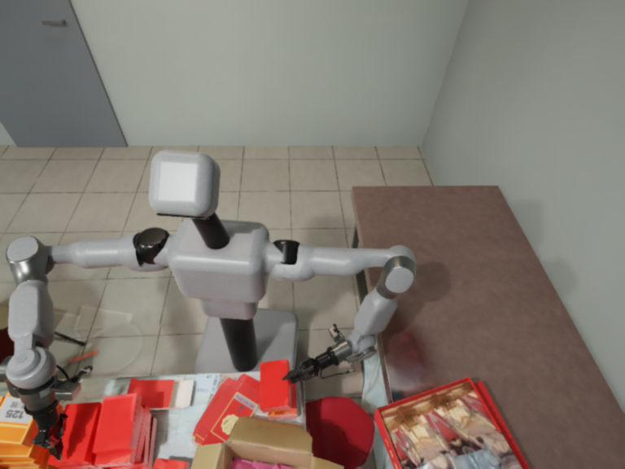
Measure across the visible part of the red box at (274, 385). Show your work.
True span ≈ 10.5 cm
Edges: (259, 385), (290, 385)
Span in pixels = 290 - 259 = 31 px
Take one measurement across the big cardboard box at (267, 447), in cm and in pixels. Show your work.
True span ≈ 15.5 cm
Edges: (267, 419), (267, 464)
Span in pixels = 464 - 419 = 45 px
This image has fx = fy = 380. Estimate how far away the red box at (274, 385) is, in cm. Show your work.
Distance = focal length × true span / span in pixels = 380 × 10.5 / 31 = 128.7 cm
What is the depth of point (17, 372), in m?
0.863
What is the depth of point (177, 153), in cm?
86.1
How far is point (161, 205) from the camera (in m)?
0.855
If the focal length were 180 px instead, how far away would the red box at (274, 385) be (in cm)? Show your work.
Distance = focal length × true span / span in pixels = 180 × 10.5 / 31 = 61.0 cm
